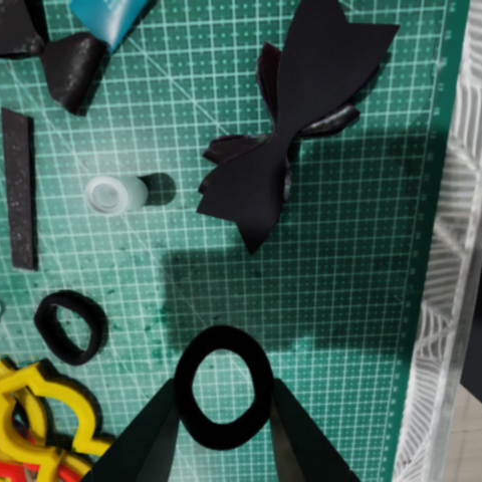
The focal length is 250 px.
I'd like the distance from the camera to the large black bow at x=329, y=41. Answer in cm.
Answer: 9.2 cm
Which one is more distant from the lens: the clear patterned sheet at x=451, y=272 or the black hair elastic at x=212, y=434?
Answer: the clear patterned sheet
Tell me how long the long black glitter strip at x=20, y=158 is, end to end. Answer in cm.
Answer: 8.0 cm
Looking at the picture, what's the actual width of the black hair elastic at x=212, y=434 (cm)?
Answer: 3.1 cm
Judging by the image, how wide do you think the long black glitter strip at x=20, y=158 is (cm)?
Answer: 1.3 cm
